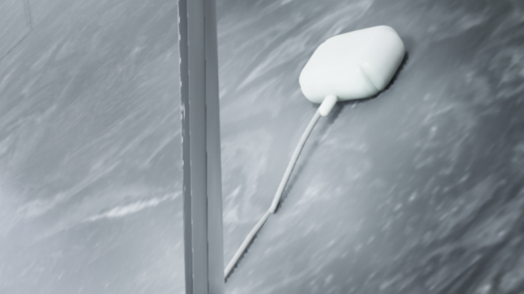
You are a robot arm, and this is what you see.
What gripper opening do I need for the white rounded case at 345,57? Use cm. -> 5.9
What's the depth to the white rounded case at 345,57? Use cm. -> 39.4
